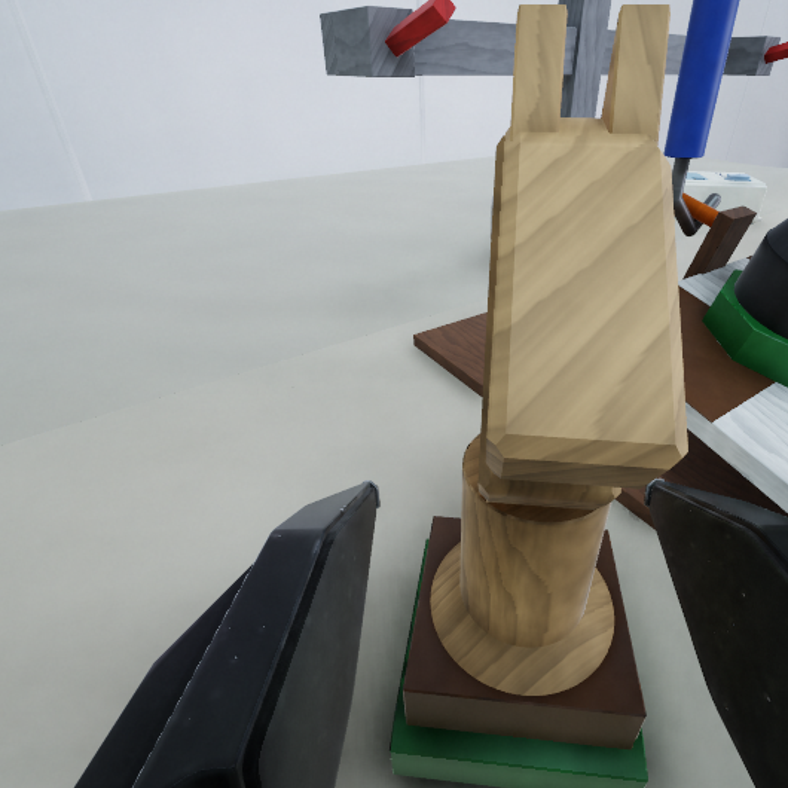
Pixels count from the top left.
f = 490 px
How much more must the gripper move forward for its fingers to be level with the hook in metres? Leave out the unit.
0.099

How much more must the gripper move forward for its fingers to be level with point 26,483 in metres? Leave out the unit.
0.060

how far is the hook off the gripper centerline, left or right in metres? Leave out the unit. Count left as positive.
-0.065

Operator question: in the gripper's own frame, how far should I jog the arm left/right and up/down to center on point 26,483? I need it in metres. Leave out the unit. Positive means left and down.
+0.149, +0.039

